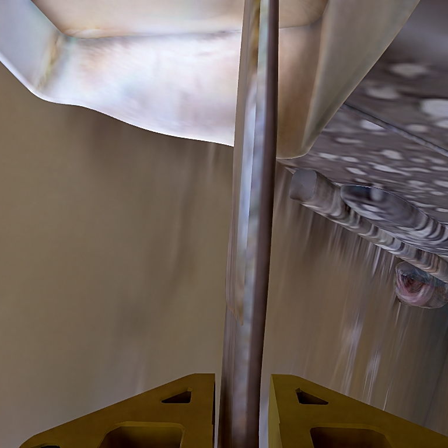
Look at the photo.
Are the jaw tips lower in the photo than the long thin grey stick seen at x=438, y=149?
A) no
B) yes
B)
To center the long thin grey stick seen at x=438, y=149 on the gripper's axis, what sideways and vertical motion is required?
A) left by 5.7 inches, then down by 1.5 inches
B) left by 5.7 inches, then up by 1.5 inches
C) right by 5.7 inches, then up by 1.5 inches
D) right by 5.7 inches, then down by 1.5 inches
D)
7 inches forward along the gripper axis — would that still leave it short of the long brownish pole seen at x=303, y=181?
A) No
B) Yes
B)
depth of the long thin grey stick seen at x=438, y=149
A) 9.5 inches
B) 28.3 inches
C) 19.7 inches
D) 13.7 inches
D)
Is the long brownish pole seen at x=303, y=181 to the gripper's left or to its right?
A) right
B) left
A)
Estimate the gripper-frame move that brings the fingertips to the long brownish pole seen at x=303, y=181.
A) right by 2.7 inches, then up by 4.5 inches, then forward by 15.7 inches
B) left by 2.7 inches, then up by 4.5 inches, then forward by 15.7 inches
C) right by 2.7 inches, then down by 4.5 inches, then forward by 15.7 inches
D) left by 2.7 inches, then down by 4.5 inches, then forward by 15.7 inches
C)
